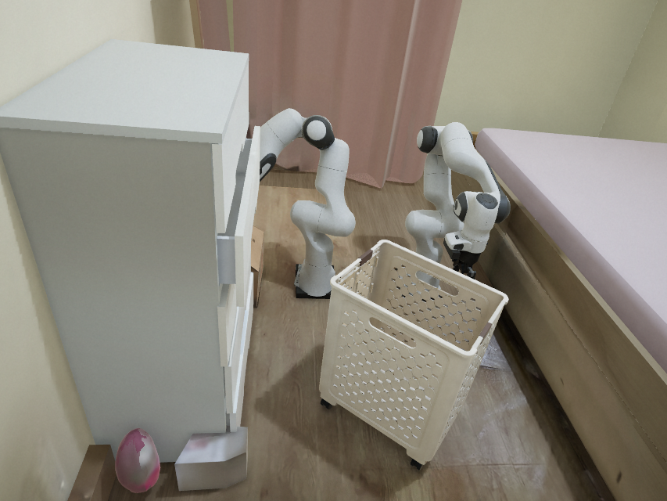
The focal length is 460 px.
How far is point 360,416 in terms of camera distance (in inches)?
54.20

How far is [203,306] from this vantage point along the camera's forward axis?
983 mm

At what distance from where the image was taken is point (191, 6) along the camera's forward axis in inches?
59.23

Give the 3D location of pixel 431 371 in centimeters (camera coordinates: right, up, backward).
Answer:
(24.3, -29.9, -112.5)

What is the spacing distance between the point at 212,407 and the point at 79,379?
31.0 centimetres

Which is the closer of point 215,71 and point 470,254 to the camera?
point 215,71

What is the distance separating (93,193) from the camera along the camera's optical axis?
0.818 m

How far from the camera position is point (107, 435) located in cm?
120.4

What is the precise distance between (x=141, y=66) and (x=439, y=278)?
36.62 inches

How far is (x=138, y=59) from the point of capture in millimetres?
1088

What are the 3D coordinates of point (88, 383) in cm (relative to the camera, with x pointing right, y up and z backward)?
(-56.6, -30.7, -108.8)

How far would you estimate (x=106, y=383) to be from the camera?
1.094 metres

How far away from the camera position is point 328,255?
1.818 m

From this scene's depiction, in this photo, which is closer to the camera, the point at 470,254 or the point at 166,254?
the point at 166,254

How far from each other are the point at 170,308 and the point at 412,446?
779 millimetres

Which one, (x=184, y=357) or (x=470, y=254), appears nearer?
(x=184, y=357)

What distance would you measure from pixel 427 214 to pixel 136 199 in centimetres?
118.8
